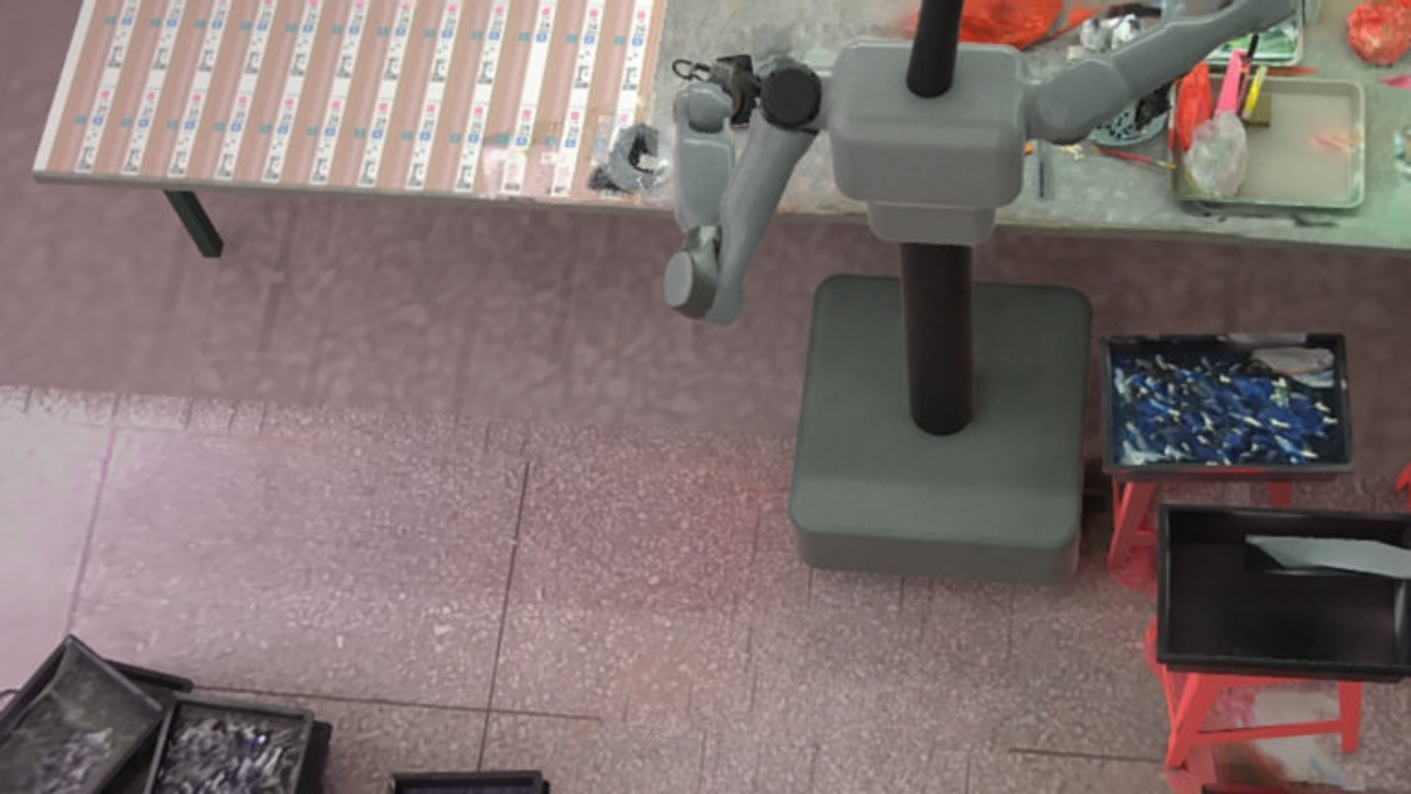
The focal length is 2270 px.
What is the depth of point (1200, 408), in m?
4.182
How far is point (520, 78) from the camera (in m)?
4.401
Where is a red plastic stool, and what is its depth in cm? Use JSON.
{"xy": [1127, 528], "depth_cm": 443.4}
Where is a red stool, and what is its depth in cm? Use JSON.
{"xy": [1193, 703], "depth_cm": 413.7}
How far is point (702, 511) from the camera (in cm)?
475.7
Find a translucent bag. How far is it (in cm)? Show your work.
Pixel: (1220, 151)
Edge pixels: (1215, 119), (1215, 196)
Size in pixels = 196 - 119 = 77 px
True size ≈ 14.1 cm
Distance from the camera = focal length · true size / size in pixels = 2270 · 14.1 / 77 = 415.7 cm
